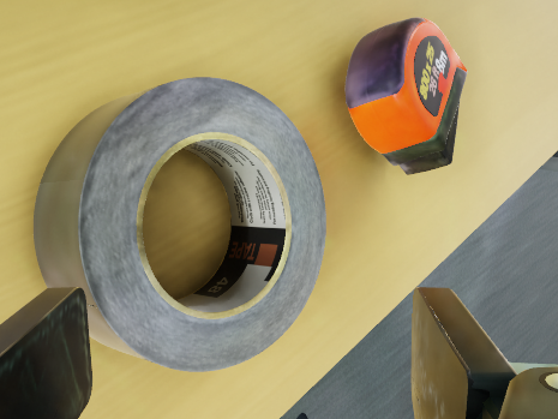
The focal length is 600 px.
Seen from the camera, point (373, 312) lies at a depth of 40 centimetres.
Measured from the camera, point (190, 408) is 31 centimetres away.
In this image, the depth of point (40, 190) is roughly 25 centimetres.
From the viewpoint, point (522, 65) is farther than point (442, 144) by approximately 16 centimetres.
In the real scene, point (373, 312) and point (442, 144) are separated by 12 centimetres, point to point.
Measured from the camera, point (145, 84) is 29 centimetres away.
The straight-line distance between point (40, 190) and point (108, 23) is 8 centimetres.
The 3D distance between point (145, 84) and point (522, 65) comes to 36 centimetres.
